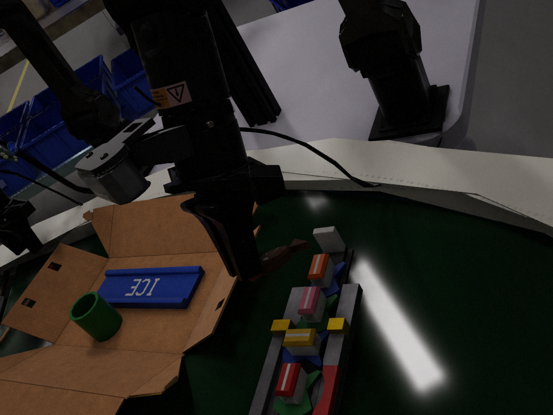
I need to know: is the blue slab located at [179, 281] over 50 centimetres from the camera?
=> Yes.
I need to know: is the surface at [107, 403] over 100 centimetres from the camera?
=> No.
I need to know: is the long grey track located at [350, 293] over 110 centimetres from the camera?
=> No.
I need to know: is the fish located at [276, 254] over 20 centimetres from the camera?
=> Yes.
